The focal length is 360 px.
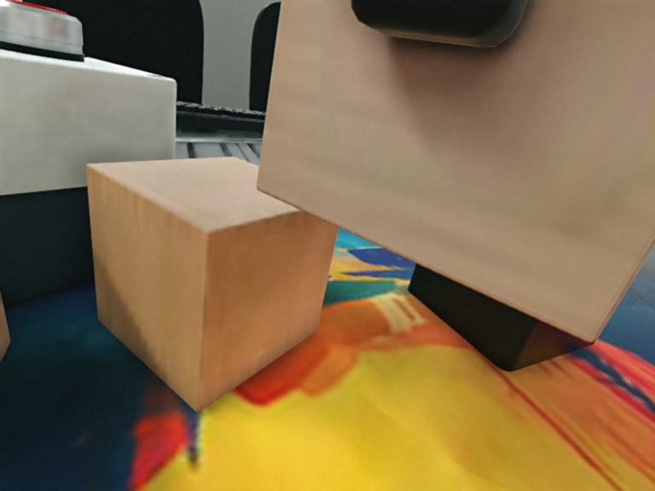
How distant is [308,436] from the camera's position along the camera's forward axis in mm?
106

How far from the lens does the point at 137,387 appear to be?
0.111 meters

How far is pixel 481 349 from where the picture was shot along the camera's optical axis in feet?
0.523

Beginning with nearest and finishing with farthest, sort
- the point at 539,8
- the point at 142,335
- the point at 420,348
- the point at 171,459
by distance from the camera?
the point at 539,8 < the point at 171,459 < the point at 142,335 < the point at 420,348

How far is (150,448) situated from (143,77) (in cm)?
12.8

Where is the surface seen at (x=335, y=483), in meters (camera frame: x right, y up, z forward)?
(0.002, -0.062, 0.095)

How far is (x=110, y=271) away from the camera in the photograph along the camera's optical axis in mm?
118

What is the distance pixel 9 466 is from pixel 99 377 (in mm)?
29

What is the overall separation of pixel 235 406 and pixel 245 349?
0.056ft

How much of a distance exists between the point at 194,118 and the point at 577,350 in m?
0.441

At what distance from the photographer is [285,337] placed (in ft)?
0.431

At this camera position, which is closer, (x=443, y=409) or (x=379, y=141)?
(x=379, y=141)

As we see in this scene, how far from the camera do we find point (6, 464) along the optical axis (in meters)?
0.085

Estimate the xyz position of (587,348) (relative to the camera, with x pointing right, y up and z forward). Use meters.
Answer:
(0.129, -0.051, 0.180)

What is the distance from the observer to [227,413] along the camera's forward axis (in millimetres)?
108

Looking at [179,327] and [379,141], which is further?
[179,327]

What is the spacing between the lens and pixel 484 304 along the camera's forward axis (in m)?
0.157
